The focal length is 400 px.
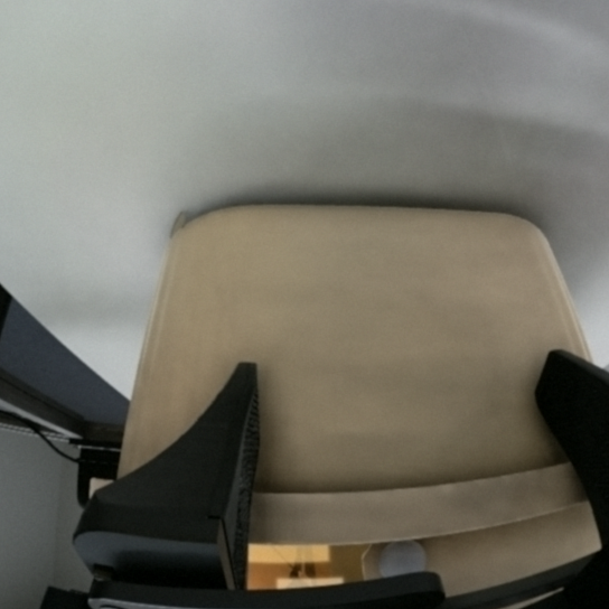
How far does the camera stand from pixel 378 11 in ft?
0.328

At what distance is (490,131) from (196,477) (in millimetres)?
157

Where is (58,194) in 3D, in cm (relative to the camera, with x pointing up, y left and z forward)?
(5.3, 11.9, 16.5)

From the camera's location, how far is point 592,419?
10.0 cm

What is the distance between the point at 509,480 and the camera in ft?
0.347

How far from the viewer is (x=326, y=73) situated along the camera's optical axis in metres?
0.121

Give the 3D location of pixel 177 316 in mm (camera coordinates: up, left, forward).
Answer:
(-5, 50, 153)

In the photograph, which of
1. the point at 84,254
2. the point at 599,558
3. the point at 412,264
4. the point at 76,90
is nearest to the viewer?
the point at 599,558

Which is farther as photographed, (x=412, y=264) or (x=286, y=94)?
(x=412, y=264)

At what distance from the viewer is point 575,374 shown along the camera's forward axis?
11.0 cm

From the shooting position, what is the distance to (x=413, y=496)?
104mm

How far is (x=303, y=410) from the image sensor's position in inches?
5.04

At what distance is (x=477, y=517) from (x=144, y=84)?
178 millimetres

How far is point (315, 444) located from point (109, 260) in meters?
0.168

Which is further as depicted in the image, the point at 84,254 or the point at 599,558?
the point at 84,254

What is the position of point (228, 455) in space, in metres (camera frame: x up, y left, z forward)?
(-0.029, 0.014, 0.073)

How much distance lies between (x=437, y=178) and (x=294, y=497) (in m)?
0.140

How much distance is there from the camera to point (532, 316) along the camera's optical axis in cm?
14.9

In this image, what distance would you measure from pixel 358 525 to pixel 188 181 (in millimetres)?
148

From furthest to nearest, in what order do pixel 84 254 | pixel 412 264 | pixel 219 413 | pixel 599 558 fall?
pixel 84 254
pixel 412 264
pixel 219 413
pixel 599 558

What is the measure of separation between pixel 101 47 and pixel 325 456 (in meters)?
0.153

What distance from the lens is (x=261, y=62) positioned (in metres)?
0.116

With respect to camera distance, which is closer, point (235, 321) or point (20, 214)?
point (235, 321)
